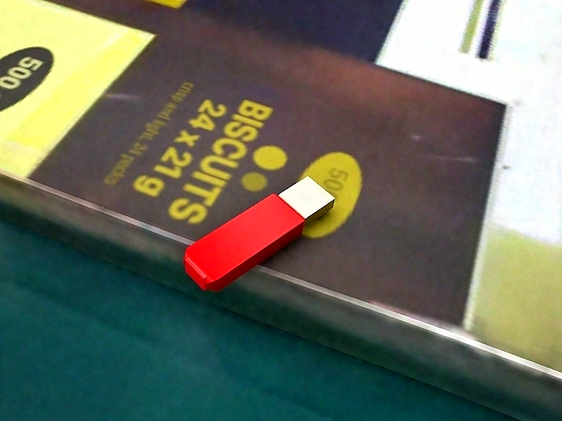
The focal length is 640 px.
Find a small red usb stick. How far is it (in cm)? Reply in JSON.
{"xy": [283, 223], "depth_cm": 18.6}
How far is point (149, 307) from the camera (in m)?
0.201
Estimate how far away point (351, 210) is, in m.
0.200
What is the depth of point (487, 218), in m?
0.203
